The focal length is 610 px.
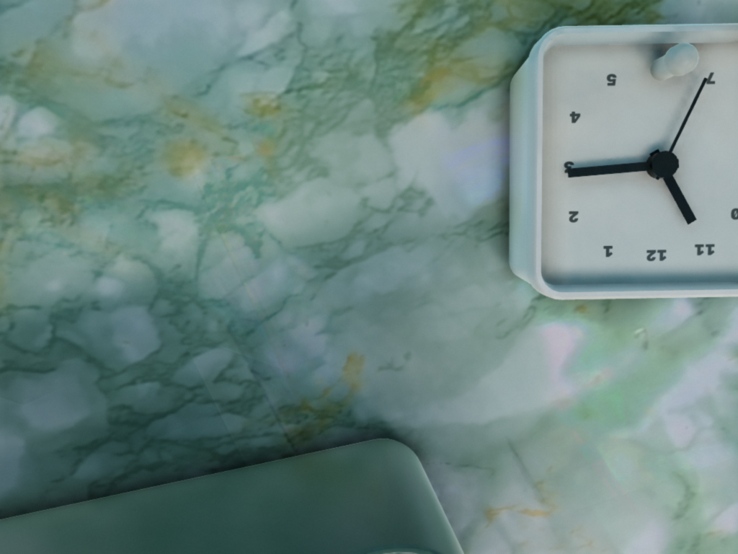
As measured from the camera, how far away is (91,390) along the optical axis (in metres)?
0.23

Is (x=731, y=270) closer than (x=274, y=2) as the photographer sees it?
Yes

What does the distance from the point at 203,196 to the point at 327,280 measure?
0.182ft

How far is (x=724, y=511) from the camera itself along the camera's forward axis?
0.784 feet

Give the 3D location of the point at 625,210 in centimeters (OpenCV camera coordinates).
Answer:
(8.0, -2.1, 19.1)

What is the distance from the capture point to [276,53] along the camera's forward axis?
0.726 feet

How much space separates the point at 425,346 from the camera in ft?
0.76

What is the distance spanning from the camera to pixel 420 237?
0.748 feet

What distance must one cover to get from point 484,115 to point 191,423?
0.527 ft

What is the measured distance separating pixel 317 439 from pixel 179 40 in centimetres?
15.7

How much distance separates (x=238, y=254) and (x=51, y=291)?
7.2 cm

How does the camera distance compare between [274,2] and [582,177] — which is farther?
[274,2]

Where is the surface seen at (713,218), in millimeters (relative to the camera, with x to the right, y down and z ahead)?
(108, -18, 191)

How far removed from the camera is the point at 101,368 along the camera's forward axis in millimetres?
232

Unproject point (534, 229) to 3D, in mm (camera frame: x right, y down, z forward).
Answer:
(50, -14, 185)

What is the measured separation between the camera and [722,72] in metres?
0.19

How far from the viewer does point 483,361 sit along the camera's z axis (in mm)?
233

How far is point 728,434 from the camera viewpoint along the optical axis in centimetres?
23.6

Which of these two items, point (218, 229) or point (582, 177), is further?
point (218, 229)

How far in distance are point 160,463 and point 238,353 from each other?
0.175ft

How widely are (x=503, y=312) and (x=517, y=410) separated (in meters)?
0.04
